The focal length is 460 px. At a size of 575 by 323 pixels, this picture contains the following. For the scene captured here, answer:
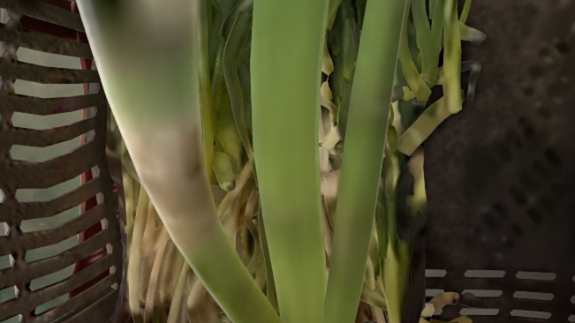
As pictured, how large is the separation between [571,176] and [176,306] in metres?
0.288

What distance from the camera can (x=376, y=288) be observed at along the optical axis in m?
0.324

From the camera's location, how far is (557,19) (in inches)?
12.25

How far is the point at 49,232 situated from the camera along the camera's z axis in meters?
0.251

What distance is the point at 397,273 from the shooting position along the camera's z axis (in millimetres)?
300

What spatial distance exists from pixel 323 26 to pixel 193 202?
0.031 meters

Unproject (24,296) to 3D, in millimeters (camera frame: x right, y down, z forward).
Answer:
(-133, 69, 239)

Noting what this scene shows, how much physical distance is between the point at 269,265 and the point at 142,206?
9.0 centimetres

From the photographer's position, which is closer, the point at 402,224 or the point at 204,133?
the point at 204,133

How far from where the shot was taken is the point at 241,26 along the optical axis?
26.5 centimetres

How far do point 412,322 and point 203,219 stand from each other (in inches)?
8.83

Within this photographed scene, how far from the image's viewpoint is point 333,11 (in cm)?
30.2

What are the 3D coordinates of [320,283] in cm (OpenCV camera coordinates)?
(0.6, 2.2, 8.3)

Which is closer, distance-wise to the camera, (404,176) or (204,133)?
(204,133)

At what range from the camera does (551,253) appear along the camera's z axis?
1.079 feet

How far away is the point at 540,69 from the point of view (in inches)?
12.45

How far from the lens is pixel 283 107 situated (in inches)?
2.60

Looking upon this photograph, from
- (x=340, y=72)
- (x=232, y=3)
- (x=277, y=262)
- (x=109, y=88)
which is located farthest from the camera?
(x=340, y=72)

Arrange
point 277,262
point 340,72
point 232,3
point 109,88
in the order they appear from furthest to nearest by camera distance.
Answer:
point 340,72, point 232,3, point 277,262, point 109,88

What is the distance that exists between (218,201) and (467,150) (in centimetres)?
18.2

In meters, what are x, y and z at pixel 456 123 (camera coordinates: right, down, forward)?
(0.123, -0.028, 0.328)

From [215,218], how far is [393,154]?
0.273 meters

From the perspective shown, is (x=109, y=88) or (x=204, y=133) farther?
(x=204, y=133)
